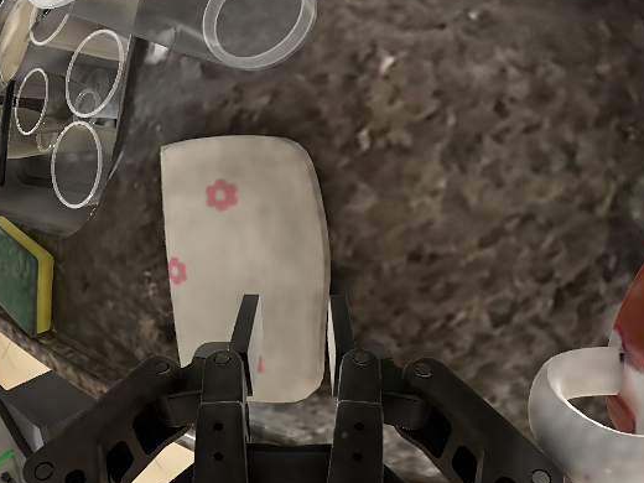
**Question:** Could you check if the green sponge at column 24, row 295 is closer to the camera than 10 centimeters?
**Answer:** Nope

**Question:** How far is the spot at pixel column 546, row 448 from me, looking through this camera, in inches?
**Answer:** 2.9 inches

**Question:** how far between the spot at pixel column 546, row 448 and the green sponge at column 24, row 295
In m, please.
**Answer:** 0.357 meters

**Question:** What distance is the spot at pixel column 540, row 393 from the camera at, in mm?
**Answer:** 85 millimeters

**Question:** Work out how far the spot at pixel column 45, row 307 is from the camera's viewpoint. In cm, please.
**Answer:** 26.6 centimeters

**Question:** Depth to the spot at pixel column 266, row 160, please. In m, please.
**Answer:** 0.179 meters

